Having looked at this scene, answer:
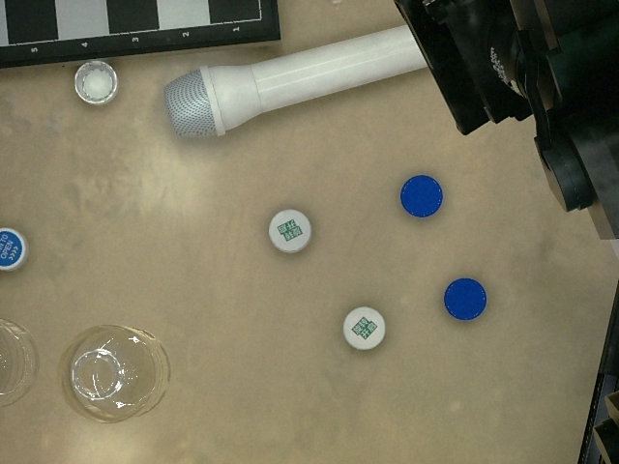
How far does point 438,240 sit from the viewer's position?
1.509m

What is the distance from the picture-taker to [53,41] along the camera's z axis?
1.499 m

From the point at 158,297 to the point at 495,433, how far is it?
0.255m

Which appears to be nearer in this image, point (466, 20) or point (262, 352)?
point (466, 20)

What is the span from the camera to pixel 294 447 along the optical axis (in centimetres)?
150.2

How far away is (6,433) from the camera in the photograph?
59.27 inches

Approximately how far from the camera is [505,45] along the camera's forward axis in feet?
3.782

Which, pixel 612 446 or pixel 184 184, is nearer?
pixel 612 446

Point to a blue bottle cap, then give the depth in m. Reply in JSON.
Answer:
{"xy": [416, 204], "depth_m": 1.498}

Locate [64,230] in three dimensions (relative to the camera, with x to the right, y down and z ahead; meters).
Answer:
(-0.173, -0.001, 1.513)

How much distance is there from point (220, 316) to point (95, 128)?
16.0 centimetres

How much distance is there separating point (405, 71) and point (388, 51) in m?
0.021

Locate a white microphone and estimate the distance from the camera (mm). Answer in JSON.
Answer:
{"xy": [300, 78], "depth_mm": 1478}

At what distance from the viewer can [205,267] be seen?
1.510m

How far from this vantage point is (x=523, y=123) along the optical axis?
1513 mm

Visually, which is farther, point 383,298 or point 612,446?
point 383,298

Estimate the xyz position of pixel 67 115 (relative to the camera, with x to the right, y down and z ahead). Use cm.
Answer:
(-17.1, -8.3, 151.8)

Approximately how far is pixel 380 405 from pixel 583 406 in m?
0.142

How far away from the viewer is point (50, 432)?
1505 mm
